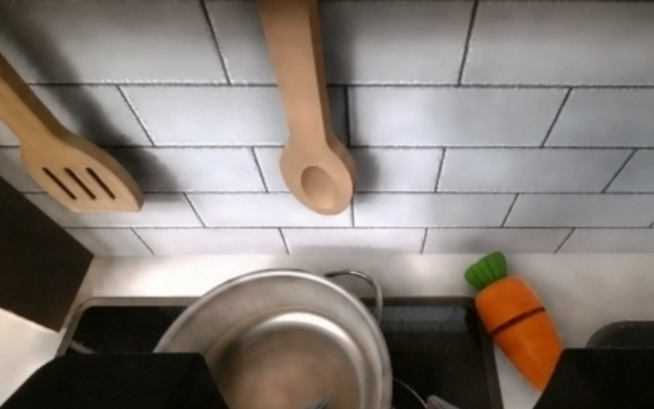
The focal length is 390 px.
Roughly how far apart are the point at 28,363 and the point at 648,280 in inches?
16.42

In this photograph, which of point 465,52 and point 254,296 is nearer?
point 465,52

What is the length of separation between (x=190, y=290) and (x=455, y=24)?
0.784 ft

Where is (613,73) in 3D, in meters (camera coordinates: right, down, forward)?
(0.121, -0.055, 0.154)

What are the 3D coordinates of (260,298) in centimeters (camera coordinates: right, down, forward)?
(-3.8, 5.8, 24.6)

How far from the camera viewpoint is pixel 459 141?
19.3cm

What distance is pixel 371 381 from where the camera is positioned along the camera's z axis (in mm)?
230

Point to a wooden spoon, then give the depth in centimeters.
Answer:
(332, 172), 18.0 centimeters

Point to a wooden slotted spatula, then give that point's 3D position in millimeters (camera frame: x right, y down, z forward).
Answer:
[7, 94], at (-116, -40, 163)

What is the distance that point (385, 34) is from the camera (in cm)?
15.2

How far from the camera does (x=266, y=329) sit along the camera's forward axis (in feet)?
0.854

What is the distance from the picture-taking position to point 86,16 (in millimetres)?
161

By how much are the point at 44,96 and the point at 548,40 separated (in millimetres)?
217

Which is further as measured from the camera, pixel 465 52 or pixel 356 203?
pixel 356 203

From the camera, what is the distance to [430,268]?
277 millimetres

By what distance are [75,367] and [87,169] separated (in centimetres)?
17.0

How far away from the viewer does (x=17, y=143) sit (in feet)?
0.725

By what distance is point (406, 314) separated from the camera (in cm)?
25.6

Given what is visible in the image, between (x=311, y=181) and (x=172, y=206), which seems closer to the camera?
(x=311, y=181)
